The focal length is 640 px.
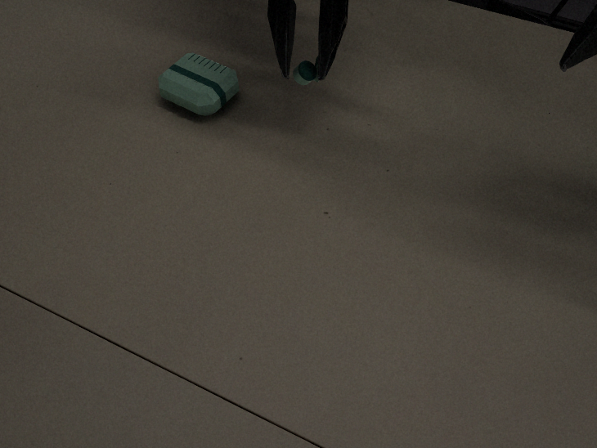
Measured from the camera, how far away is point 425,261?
0.392 m

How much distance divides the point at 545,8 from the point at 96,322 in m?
1.814

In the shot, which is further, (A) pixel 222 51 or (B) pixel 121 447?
(A) pixel 222 51

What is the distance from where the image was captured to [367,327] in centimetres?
36.5

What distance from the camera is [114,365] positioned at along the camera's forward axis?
0.354m

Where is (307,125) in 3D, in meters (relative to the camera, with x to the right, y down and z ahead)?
(0.006, -0.072, 0.467)

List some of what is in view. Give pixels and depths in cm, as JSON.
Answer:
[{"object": "mint green earbud case", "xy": [212, 89], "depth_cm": 46.3}]

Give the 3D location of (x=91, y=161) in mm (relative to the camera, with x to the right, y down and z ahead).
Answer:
(-146, -44, 450)

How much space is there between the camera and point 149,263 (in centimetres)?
39.6

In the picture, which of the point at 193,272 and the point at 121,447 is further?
the point at 193,272

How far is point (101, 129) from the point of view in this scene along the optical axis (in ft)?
1.541

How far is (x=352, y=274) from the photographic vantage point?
1.271 feet

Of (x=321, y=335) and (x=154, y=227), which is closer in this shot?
(x=321, y=335)

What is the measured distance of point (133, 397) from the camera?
1.121ft

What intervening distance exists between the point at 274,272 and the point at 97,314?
0.106 meters

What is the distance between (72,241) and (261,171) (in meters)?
0.132

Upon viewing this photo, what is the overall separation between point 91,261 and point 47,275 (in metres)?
0.027

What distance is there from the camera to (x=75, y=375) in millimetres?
350
